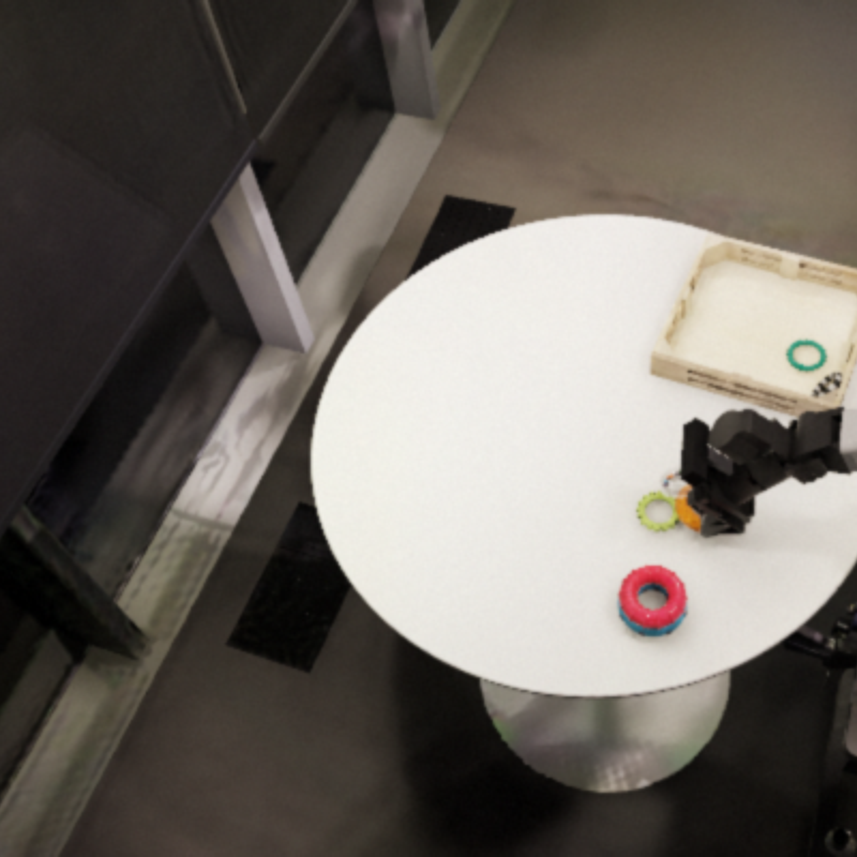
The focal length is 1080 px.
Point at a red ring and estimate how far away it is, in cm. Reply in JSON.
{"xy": [673, 607], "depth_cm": 148.7}
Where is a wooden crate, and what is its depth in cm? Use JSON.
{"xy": [755, 311], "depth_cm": 181.4}
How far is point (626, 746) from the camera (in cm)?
248.5
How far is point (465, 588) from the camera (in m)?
1.60
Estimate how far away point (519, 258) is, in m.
1.95
